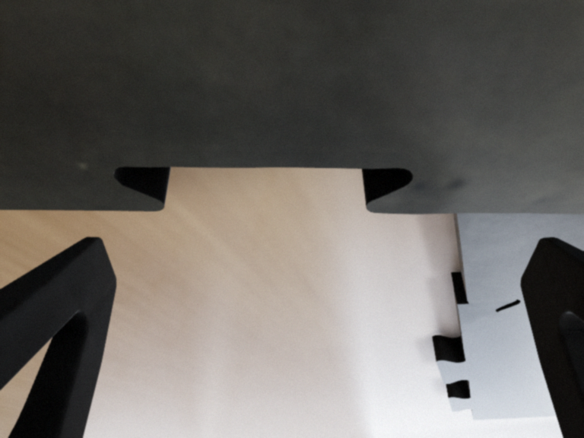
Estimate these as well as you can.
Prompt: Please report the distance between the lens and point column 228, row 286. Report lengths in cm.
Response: 24.2 centimeters

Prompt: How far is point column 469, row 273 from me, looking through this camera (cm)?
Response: 18.6 centimeters

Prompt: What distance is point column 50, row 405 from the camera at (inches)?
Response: 3.1 inches

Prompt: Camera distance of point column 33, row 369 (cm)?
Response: 38.9 centimeters

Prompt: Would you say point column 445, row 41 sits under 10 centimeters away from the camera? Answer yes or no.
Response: yes

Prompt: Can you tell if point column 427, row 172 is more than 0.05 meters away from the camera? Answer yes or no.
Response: yes

